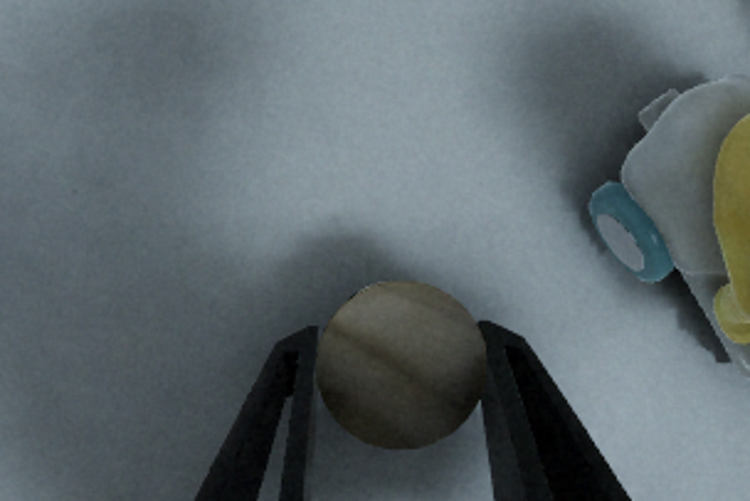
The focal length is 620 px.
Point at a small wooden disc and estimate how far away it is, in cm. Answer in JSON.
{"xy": [428, 344], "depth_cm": 11.0}
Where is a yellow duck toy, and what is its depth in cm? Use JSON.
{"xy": [714, 188], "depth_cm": 10.7}
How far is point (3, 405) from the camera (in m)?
0.151
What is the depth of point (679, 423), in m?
0.143
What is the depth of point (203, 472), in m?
0.148
